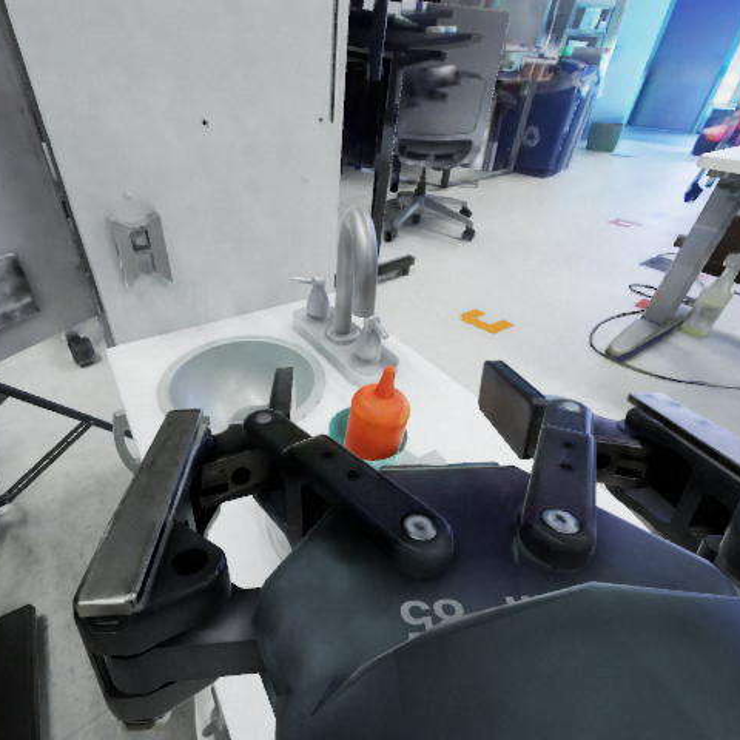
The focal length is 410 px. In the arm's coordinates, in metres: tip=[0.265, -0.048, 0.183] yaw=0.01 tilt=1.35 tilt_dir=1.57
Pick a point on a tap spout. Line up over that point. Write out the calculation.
Tap spout: pixel (350, 247)
Going straight down, the gripper lands at: (355, 564)
Offset right in the image ≈ 0.011 m
Offset up in the image ≈ 0.248 m
Image right, in the arm's axes = (cos(yaw), sin(yaw)) = (cos(0.01), sin(0.01)) = (1.000, 0.010)
Image up, in the arm's axes = (-sin(yaw), cos(yaw)) = (-0.010, 1.000)
Move = offset right × image right + offset up × image up = 0.011 × (1.000, 0.010) + 0.248 × (-0.010, 1.000) = (0.009, 0.248) m
Target = tip + move = (0.265, -0.048) + (0.009, 0.248) = (0.274, 0.200) m
Length of the move = √(0.009² + 0.248²) = 0.248 m
Lined up before moving (within 0.02 m)? 0.248 ≥ 0.02, so no
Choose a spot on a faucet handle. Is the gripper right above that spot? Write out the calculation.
Faucet handle: pixel (321, 304)
Going straight down, the gripper lands at: (355, 564)
Offset right in the image ≈ -0.012 m
Offset up in the image ≈ 0.289 m
Image right, in the arm's axes = (cos(yaw), sin(yaw)) = (cos(0.01), sin(0.01)) = (1.000, 0.010)
Image up, in the arm's axes = (-sin(yaw), cos(yaw)) = (-0.010, 1.000)
Move = offset right × image right + offset up × image up = -0.012 × (1.000, 0.010) + 0.289 × (-0.010, 1.000) = (-0.015, 0.289) m
Target = tip + move = (0.265, -0.048) + (-0.015, 0.289) = (0.250, 0.241) m
Length of the move = √((-0.015)² + 0.289²) = 0.289 m
Lined up (within 0.02 m)? 0.289 ≥ 0.02, so no
